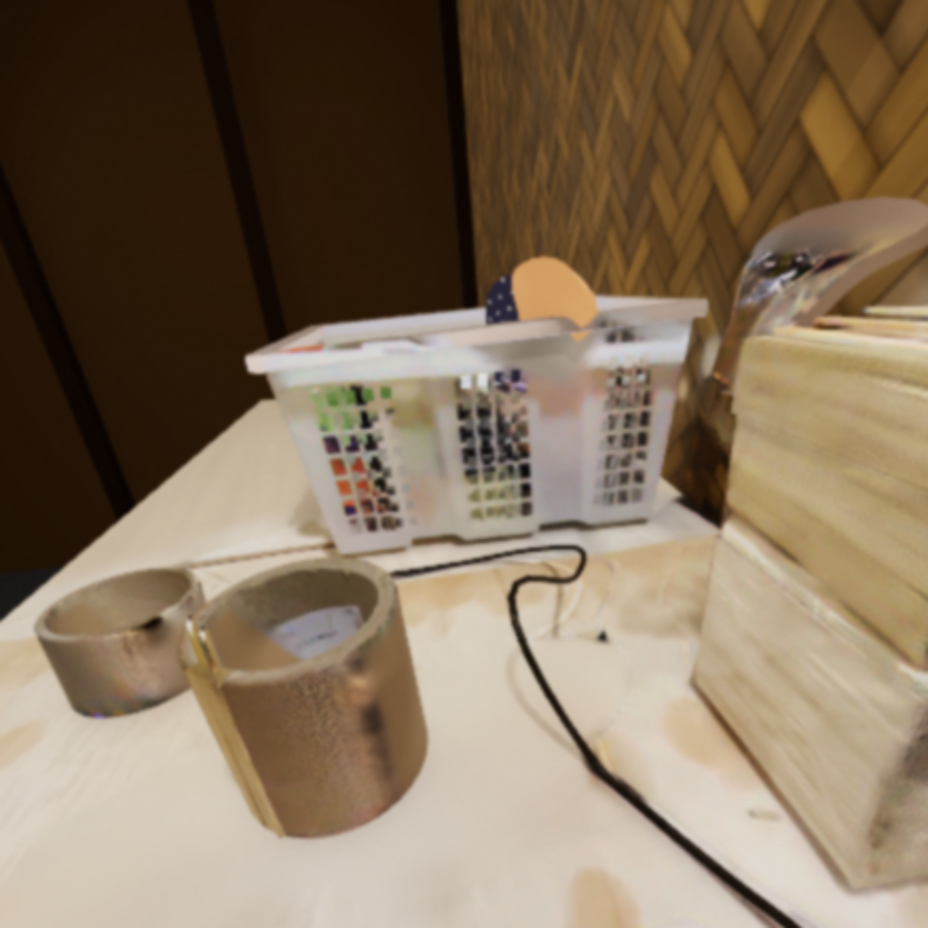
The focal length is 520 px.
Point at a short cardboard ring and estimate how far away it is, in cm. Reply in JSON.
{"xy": [113, 673], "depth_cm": 29.9}
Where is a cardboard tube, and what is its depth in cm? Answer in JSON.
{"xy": [313, 721], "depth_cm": 20.6}
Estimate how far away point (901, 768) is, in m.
0.175
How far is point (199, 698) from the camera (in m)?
0.208
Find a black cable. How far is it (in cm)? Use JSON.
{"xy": [654, 817], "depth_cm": 23.1}
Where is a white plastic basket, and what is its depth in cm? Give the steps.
Pixel: (559, 413)
Endpoints: (285, 423), (680, 378)
Apparent size = √((680 - 285)² + (423 - 378)²) = 398 px
Real size ≈ 33.3 cm
Depth = focal length × real size / apparent size = 520 × 33.3 / 398 = 43.5 cm
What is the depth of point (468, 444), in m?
0.461
